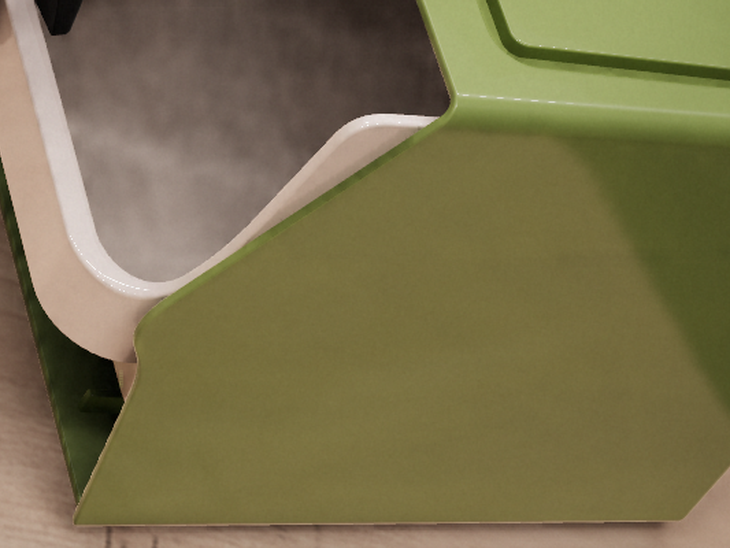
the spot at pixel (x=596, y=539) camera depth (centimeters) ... 66
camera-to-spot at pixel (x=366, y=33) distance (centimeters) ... 70
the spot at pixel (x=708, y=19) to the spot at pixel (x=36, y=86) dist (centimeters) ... 12
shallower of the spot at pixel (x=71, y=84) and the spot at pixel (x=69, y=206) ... spot at pixel (x=69, y=206)
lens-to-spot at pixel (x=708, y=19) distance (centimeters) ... 56
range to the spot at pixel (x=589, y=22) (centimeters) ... 55
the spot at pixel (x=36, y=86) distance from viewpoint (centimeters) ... 57
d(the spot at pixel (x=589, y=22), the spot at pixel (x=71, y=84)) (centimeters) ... 14
